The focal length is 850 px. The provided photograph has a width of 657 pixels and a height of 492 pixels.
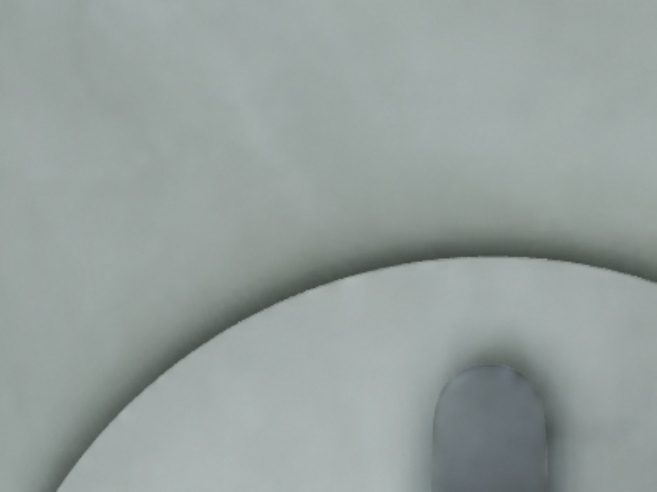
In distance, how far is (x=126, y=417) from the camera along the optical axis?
0.17 m

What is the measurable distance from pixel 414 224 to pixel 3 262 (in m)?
0.08

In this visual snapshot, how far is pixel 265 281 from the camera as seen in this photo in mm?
179

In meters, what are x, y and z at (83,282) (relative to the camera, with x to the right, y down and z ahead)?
(-0.048, 0.008, 0.186)

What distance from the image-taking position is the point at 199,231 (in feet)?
0.60

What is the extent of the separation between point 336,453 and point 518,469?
36 mm

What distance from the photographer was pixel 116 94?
0.620 ft

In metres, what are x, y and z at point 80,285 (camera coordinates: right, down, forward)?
(-0.049, 0.009, 0.186)

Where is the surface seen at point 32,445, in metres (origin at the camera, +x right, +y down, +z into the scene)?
(-0.059, 0.041, 0.185)

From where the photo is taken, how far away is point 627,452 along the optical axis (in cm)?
15.1

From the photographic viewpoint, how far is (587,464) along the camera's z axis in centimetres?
15.3

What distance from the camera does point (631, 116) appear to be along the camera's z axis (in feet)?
0.55

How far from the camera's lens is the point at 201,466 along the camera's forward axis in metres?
0.17

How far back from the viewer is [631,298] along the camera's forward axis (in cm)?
15.4
